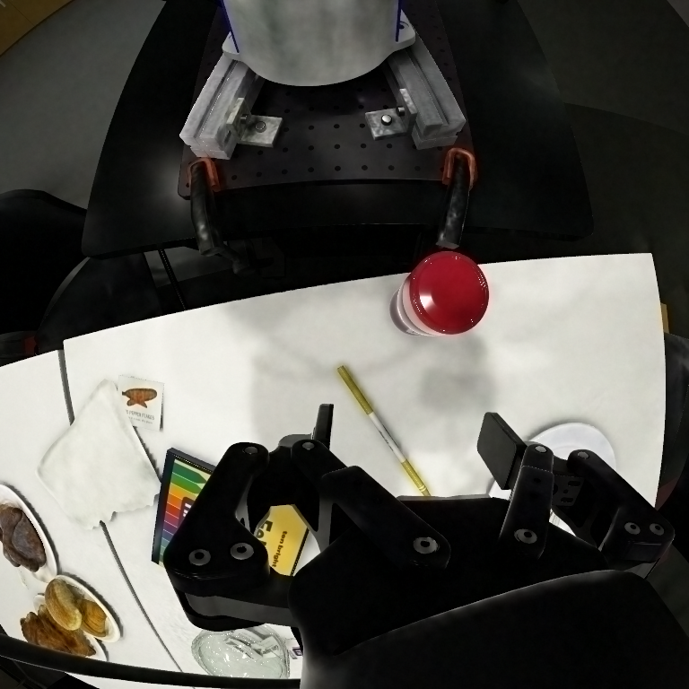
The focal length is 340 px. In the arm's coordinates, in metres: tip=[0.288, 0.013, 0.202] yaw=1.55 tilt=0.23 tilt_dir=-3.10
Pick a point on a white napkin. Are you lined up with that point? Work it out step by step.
White napkin: pixel (79, 474)
Spot straight below the gripper: (381, 382)
Error right in the picture ≈ -0.359 m
Error up in the picture ≈ -0.152 m
Picture right, in the arm's axes = (cos(yaw), sin(yaw)) = (cos(1.55), sin(1.55)) = (0.021, 1.000)
Picture up, in the arm's axes = (-sin(yaw), cos(yaw)) = (-1.000, 0.021)
Move = error right × picture right + error up × picture up = -0.359 × (0.021, 1.000) + (-0.152) × (-1.000, 0.021) = (0.144, -0.362) m
Goal = tip + move = (0.288, 0.013) + (0.144, -0.362) = (0.432, -0.349) m
Distance to move = √(0.144² + (-0.362)²) = 0.390 m
Lined up (within 0.02 m)? 0.390 ≥ 0.02, so no
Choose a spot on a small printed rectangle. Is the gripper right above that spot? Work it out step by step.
Small printed rectangle: pixel (149, 398)
Spot straight below the gripper: (381, 382)
Error right in the picture ≈ -0.238 m
Error up in the picture ≈ -0.038 m
Picture right, in the arm's axes = (cos(yaw), sin(yaw)) = (cos(1.55), sin(1.55)) = (0.021, 1.000)
Picture up, in the arm's axes = (-sin(yaw), cos(yaw)) = (-1.000, 0.021)
Move = error right × picture right + error up × picture up = -0.238 × (0.021, 1.000) + (-0.038) × (-1.000, 0.021) = (0.033, -0.239) m
Goal = tip + move = (0.288, 0.013) + (0.033, -0.239) = (0.321, -0.226) m
Distance to move = √(0.033² + (-0.239)²) = 0.241 m
Lined up (within 0.02 m)? 0.241 ≥ 0.02, so no
